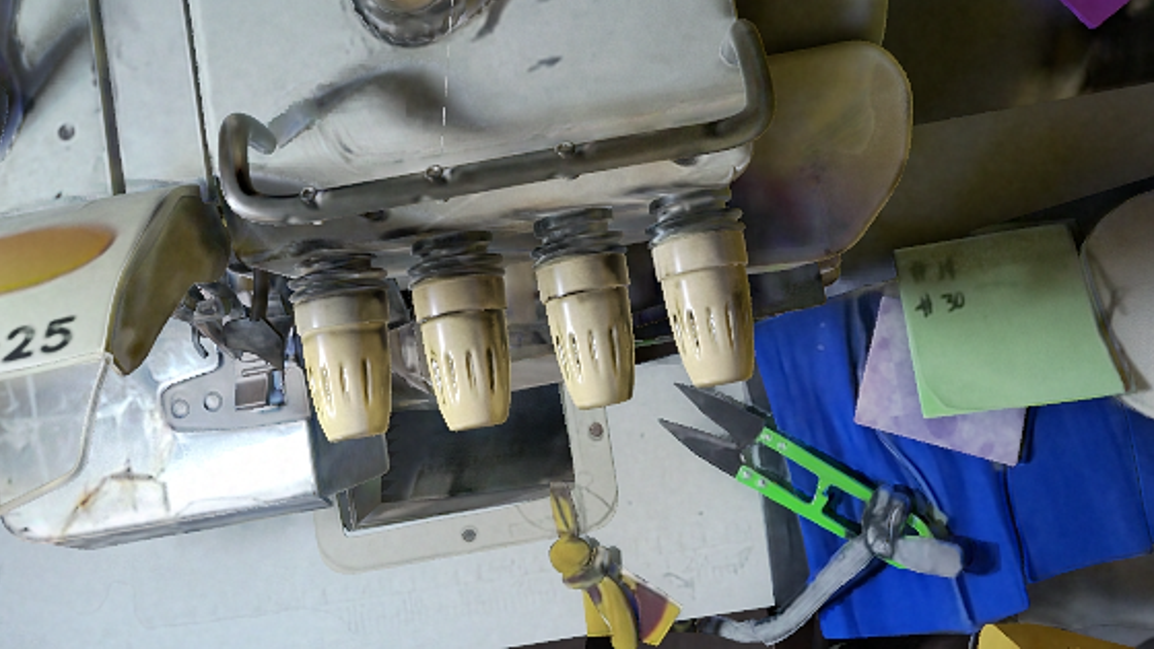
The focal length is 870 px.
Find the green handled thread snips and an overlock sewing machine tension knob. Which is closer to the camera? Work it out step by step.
Green handled thread snips: at (734, 466), depth ~ 36.5 cm
Overlock sewing machine tension knob: at (345, 376), depth ~ 19.8 cm
Depths: 19.8 < 36.5
Closer: overlock sewing machine tension knob
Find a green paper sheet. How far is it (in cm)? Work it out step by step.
Pixel: (994, 287)
Opposite edges: (909, 338), (1093, 307)
Size in pixels = sqrt((1093 - 909)**2 + (338 - 307)**2) = 187 px
Physical size ~ 7.6 cm
Distance = focal length * physical size / size in pixels = 870 * 7.6 / 187 = 35.4 cm
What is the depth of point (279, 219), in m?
0.164
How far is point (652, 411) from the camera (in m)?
0.374
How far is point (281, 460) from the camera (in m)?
0.286
